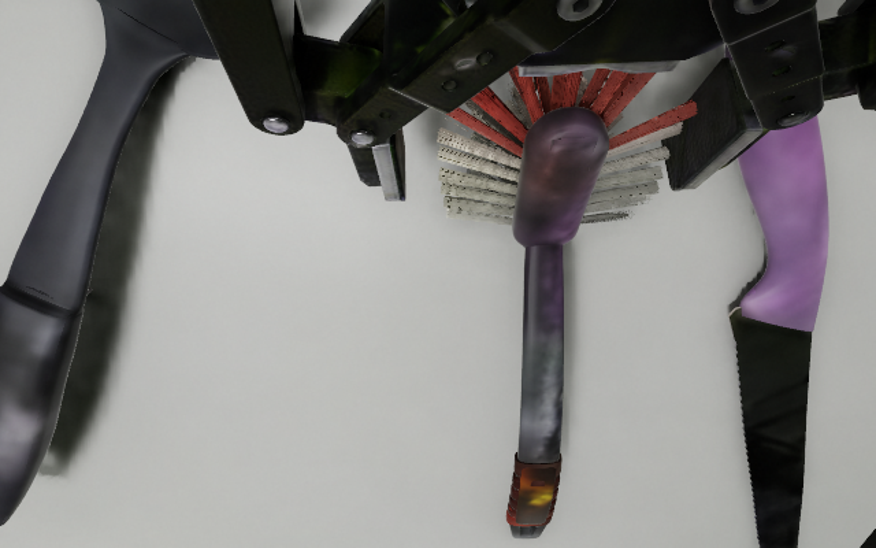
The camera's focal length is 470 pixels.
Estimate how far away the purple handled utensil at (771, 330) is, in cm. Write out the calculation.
Physical size: about 3.6 cm
Opposite edges: (730, 328), (811, 332)
Size in pixels = sqrt((811 - 730)^2 + (332 - 328)^2) = 81 px
Distance = focal length * physical size / size in pixels = 470 * 3.6 / 81 = 20.9 cm
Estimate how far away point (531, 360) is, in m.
0.188
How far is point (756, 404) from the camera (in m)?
0.237
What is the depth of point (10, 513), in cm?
22.5
